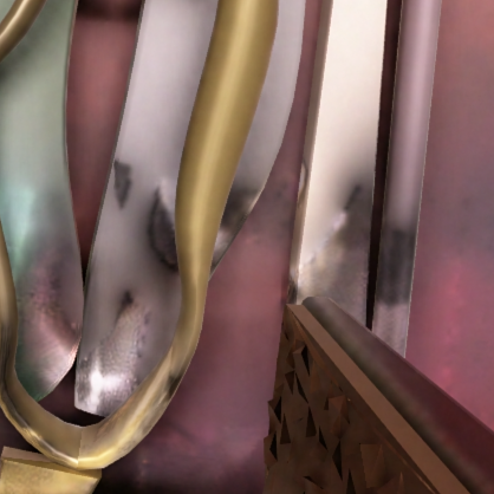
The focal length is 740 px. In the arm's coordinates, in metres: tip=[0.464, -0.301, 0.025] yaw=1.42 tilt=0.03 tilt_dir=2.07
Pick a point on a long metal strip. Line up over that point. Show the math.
Long metal strip: at (333, 163)
Spot straight below the gripper: (101, 327)
Offset right in the image ≈ 0.036 m
Offset up in the image ≈ 0.027 m
Image right, in the arm's axes = (cos(yaw), sin(yaw)) = (cos(1.42), sin(1.42)) = (0.150, 0.989)
Image up, in the arm's axes = (-sin(yaw), cos(yaw)) = (-0.989, 0.150)
Move = offset right · image right + offset up · image up = 0.036 · (0.150, 0.989) + 0.027 · (-0.989, 0.150) = (-0.021, 0.040) m
Goal = tip + move = (0.464, -0.301) + (-0.021, 0.040) = (0.443, -0.261) m
Length of the move = √((-0.021)² + 0.040²) = 0.045 m
Lined up before moving (within 0.02 m)? 0.045 ≥ 0.02, so no
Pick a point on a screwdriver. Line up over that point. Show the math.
Screwdriver: at (403, 145)
Spot straight below the gripper: (101, 327)
Offset right in the image ≈ 0.045 m
Offset up in the image ≈ 0.030 m
Image right, in the arm's axes = (cos(yaw), sin(yaw)) = (cos(1.42), sin(1.42)) = (0.150, 0.989)
Image up, in the arm's axes = (-sin(yaw), cos(yaw)) = (-0.989, 0.150)
Move = offset right · image right + offset up · image up = 0.045 · (0.150, 0.989) + 0.030 · (-0.989, 0.150) = (-0.023, 0.049) m
Goal = tip + move = (0.464, -0.301) + (-0.023, 0.049) = (0.441, -0.252) m
Length of the move = √((-0.023)² + 0.049²) = 0.054 m
Lined up before moving (within 0.02 m)? 0.054 ≥ 0.02, so no
